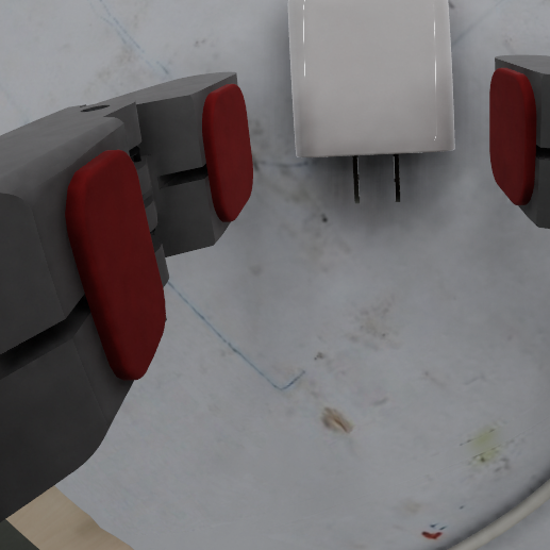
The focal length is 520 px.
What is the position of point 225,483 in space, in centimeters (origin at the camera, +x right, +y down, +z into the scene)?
(-2.4, 9.3, 22.0)

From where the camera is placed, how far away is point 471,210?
0.17 metres

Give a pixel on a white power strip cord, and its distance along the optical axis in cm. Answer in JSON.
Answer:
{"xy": [503, 527], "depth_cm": 19.9}

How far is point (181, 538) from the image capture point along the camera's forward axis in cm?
23.6

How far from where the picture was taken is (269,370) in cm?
20.0

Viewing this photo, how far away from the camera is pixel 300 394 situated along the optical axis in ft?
0.66

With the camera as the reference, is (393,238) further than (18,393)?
Yes

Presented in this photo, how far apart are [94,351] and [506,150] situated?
0.326 feet

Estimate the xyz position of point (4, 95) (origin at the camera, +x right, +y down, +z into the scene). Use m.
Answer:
(-0.113, -0.068, 0.186)

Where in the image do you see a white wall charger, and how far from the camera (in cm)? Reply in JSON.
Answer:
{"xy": [386, 57], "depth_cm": 13.4}

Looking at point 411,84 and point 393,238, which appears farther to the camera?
point 393,238

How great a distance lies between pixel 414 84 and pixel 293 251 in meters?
0.07

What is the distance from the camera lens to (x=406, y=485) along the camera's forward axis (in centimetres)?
20.7

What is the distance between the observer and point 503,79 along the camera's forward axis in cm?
10.7

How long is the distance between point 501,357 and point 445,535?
0.10m

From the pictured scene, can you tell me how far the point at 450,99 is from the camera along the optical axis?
0.14m

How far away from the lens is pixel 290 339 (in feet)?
0.64

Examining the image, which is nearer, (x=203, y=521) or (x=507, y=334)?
(x=507, y=334)

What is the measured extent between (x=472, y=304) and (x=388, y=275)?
0.109 ft
